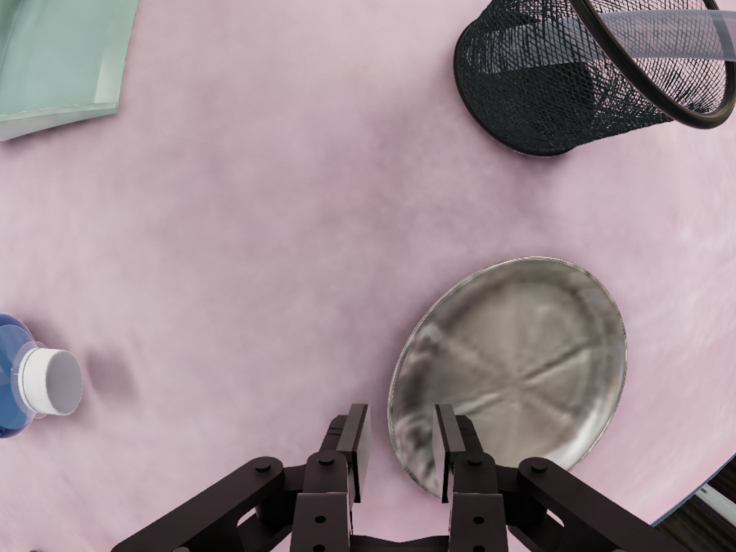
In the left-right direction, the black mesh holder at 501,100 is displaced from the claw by 0.040m to the right.
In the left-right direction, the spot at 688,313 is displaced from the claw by 0.207m to the right.
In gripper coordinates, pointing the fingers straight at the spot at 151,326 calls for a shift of 0.117m to the left and 0.038m up.
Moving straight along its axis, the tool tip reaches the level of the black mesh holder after 0.017m.
